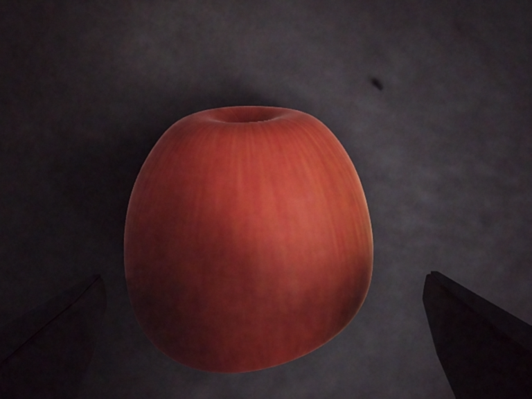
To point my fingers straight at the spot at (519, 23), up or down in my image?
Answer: Up, in the camera frame.
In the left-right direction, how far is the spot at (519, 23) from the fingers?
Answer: It comes to 10.7 centimetres to the right.
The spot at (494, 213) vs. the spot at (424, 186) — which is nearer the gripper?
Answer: The nearer one: the spot at (424, 186).
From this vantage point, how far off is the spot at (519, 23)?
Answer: About 19.7 centimetres.
